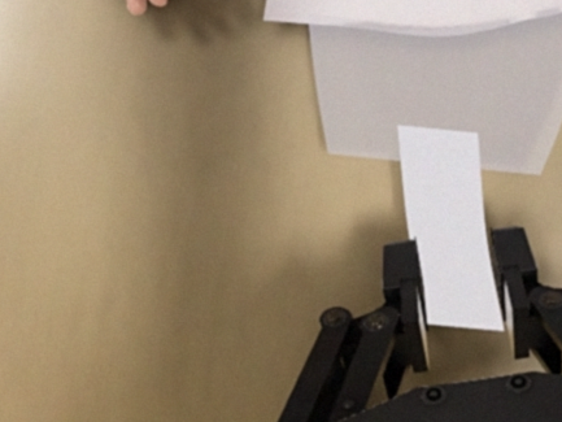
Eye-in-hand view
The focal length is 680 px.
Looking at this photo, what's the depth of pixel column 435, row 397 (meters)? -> 0.126 metres
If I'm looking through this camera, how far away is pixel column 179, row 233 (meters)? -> 0.205 metres
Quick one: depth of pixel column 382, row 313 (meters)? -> 0.152 metres
